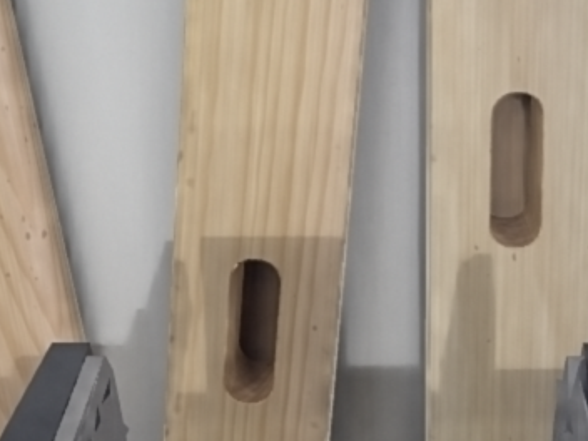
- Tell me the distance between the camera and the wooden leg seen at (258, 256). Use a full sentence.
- From the lens, the wooden leg seen at (258, 256) is about 0.185 meters away.
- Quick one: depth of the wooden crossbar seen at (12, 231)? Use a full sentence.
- From the viewpoint of this photo, the wooden crossbar seen at (12, 231) is 0.200 meters away.
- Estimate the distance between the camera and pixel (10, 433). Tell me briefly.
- Along the camera's viewing axis, pixel (10, 433) is 0.098 meters out.
